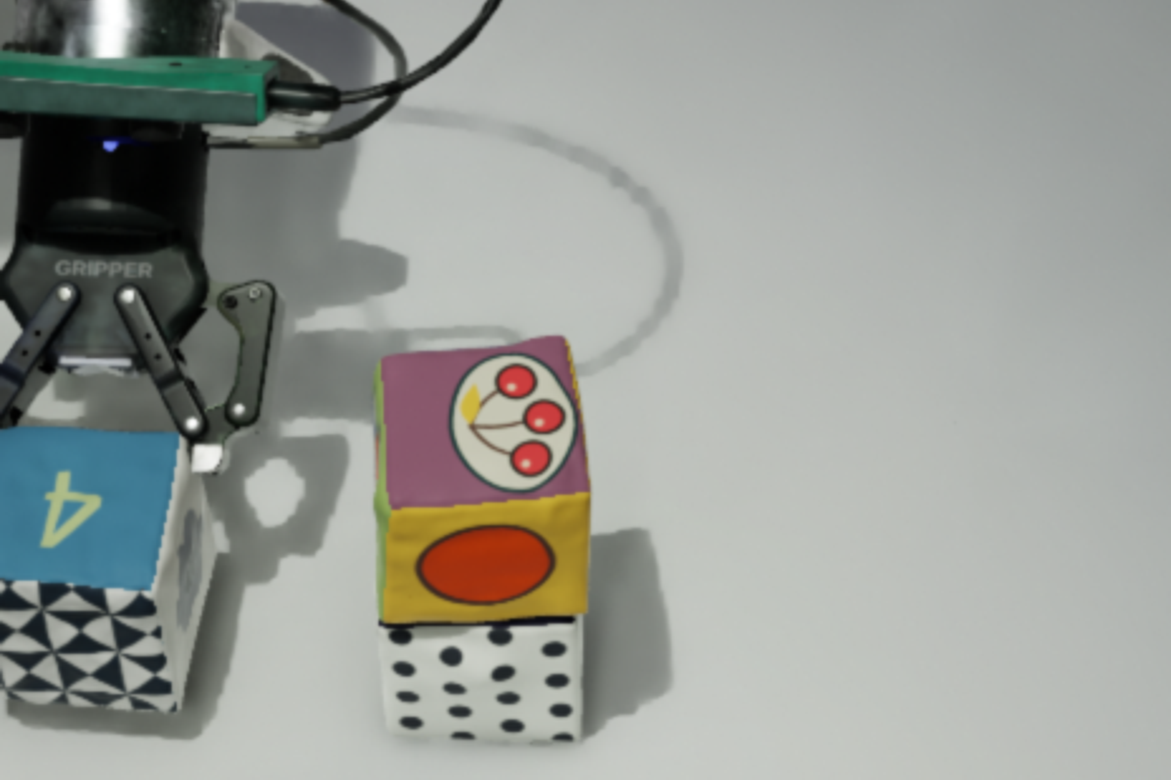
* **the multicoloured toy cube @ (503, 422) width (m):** 0.08
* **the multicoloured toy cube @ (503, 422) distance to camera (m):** 1.20
